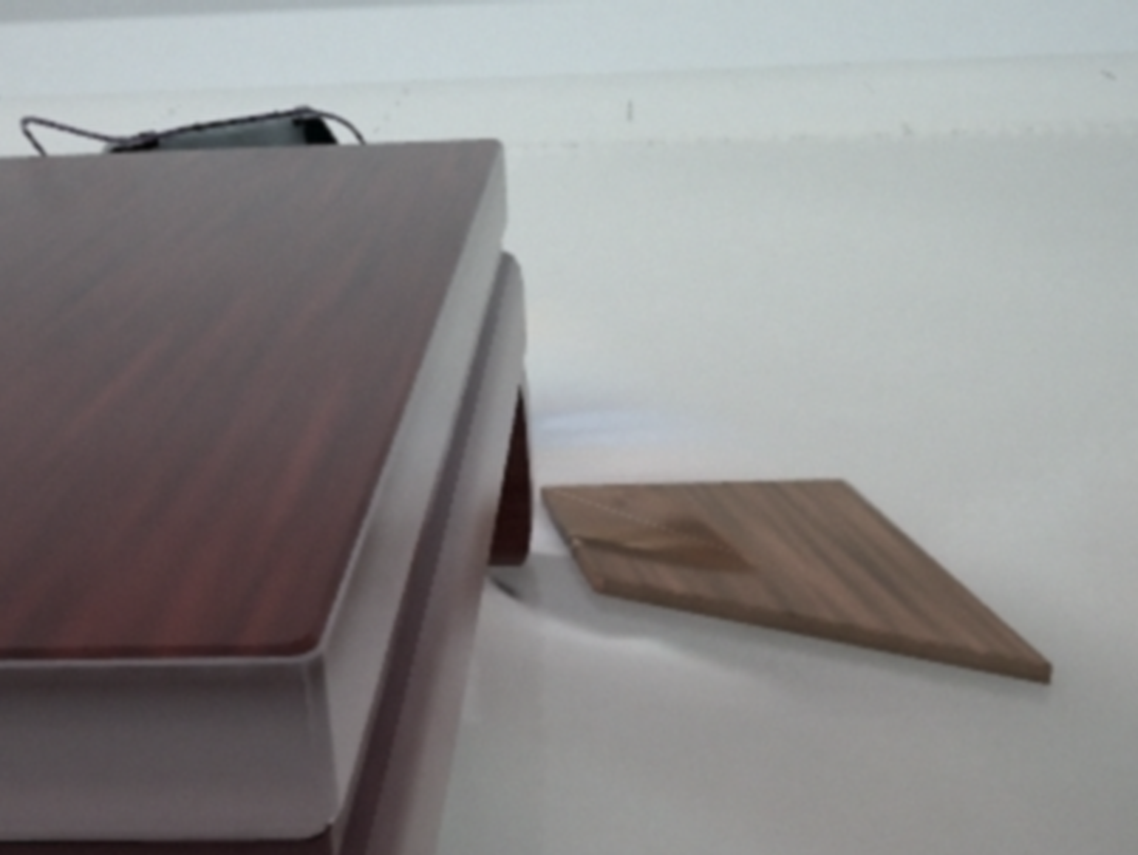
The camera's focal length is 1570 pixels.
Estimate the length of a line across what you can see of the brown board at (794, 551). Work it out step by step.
Actual size ≈ 53.8 cm
Edge pixels: (541, 500), (964, 586)
Size in pixels = √((964 − 541)² + (586 − 500)²) = 432 px
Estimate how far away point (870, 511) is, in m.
1.904
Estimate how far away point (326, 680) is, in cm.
67.5
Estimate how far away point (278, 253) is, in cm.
128.4
